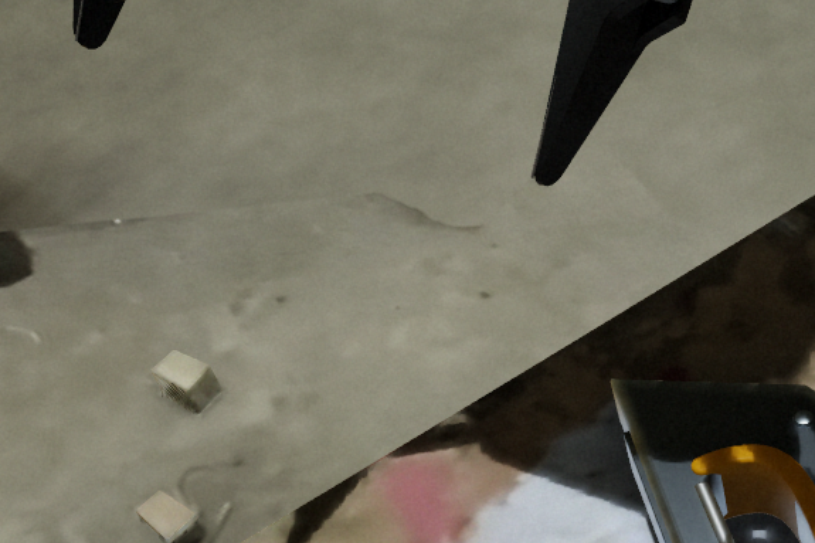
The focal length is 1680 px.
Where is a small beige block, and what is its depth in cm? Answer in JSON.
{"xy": [187, 393], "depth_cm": 113.9}
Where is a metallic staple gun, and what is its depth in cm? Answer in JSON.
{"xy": [808, 437], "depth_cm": 40.2}
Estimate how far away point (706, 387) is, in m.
0.417
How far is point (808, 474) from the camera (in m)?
0.395
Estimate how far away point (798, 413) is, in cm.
40.6
